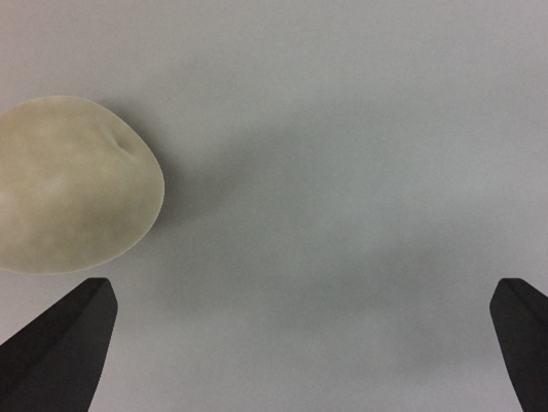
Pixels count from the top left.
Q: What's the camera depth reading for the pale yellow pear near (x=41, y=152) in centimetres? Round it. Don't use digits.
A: fifteen centimetres
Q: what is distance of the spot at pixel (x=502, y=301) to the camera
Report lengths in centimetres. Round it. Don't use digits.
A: nine centimetres
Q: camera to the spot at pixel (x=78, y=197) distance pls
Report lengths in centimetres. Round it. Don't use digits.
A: fifteen centimetres
